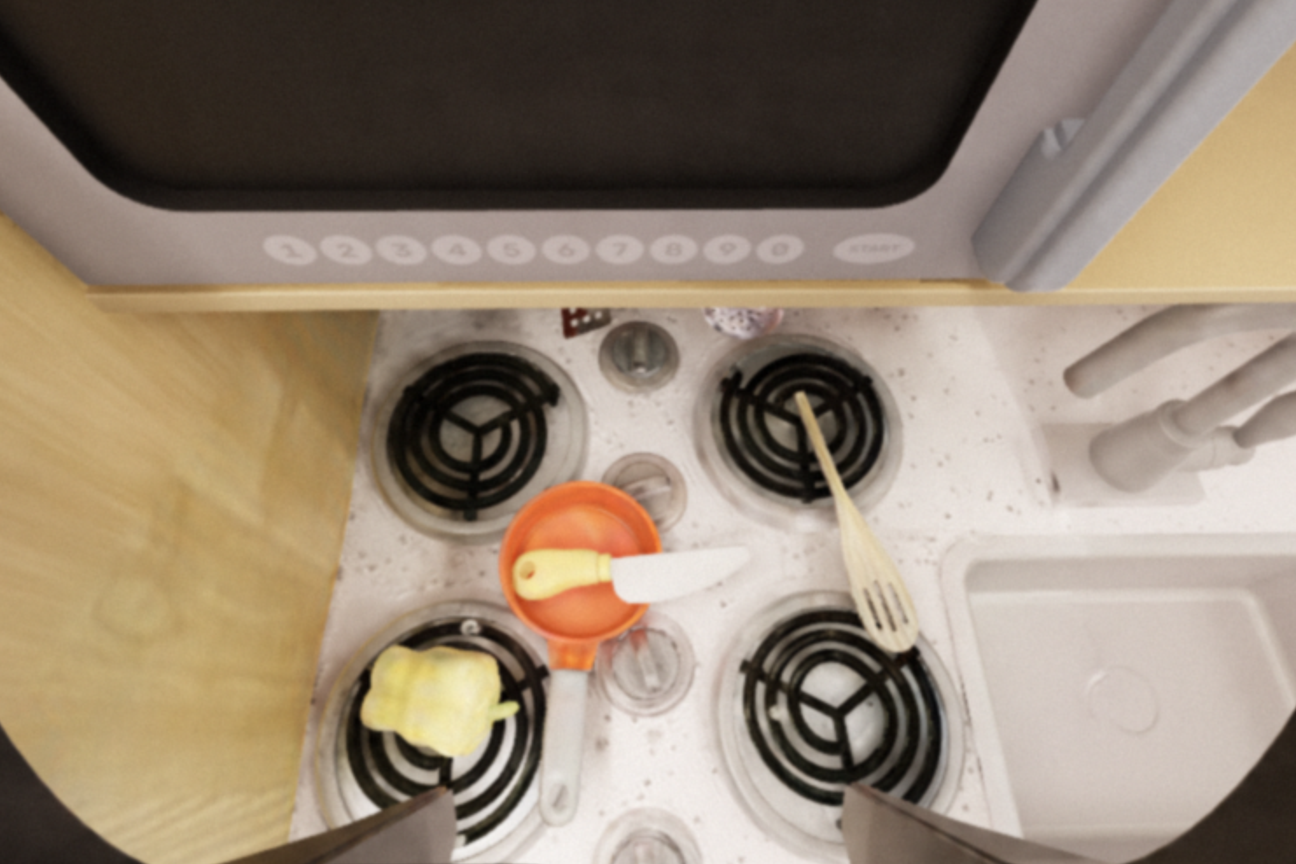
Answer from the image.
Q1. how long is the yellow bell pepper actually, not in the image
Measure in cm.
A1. 6.7cm.

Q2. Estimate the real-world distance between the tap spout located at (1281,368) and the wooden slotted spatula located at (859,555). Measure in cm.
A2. 21.7cm.

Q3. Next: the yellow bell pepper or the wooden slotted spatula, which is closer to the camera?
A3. The yellow bell pepper.

